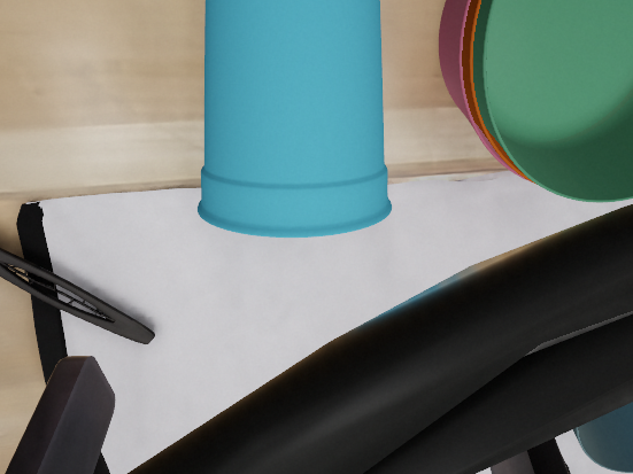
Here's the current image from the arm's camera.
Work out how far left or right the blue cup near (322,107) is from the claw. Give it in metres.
right 0.007
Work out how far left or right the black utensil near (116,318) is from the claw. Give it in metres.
left 0.091
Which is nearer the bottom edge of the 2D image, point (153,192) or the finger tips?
the finger tips
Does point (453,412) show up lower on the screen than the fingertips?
yes
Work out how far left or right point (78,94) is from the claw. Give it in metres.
left 0.093
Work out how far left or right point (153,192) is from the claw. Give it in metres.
left 0.068
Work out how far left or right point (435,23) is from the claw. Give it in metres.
right 0.059
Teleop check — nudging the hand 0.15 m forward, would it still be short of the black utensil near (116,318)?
no
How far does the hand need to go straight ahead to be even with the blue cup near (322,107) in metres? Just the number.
0.060
